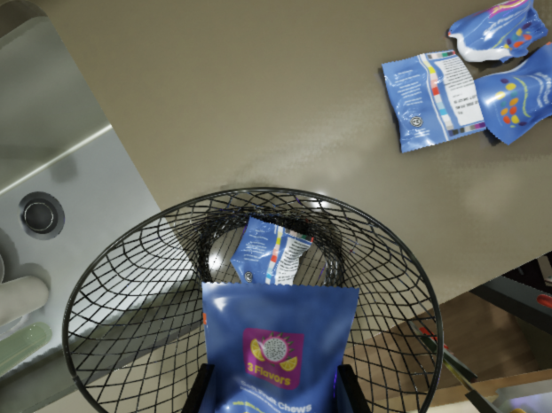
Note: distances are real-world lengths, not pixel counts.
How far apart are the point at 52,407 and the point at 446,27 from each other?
585 millimetres

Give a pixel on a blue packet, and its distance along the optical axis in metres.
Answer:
(302,331), 0.086 metres

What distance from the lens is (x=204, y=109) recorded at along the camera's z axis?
204 millimetres

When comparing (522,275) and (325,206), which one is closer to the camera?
(325,206)

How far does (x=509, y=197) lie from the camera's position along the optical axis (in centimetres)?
19.9

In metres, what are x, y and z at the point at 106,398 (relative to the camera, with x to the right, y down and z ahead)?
(-0.193, 0.220, 0.234)

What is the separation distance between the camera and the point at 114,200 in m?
0.442

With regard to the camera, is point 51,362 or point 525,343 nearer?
point 51,362

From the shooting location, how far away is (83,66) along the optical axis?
0.205 m

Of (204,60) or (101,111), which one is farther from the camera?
(101,111)

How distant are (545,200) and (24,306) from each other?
84.3cm

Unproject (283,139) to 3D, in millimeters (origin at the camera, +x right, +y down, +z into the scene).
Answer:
(8, -68, 203)

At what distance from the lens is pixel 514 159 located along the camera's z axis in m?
0.196

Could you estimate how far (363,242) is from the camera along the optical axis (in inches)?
8.20

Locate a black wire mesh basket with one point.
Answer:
(91, 266)

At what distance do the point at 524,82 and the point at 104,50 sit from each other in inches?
15.63

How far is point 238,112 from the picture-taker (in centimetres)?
20.3

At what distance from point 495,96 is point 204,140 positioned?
27.9 cm

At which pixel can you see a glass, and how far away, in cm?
(16, 344), 41.0 cm

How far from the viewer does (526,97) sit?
179 mm
